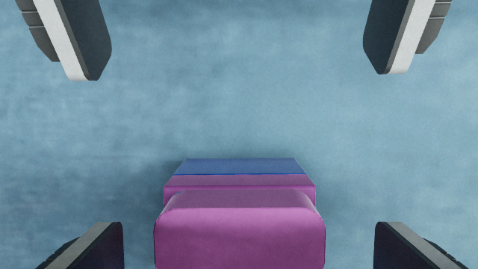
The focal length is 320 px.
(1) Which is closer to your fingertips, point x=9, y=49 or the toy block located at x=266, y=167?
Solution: toy block located at x=266, y=167
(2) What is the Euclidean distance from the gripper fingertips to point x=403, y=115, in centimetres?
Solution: 12.2
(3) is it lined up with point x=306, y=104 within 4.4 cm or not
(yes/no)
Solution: no
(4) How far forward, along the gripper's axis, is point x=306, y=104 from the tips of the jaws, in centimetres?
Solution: 7.3
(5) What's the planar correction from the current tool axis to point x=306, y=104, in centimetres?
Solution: right: 3.5, up: 4.6
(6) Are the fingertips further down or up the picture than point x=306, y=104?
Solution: down
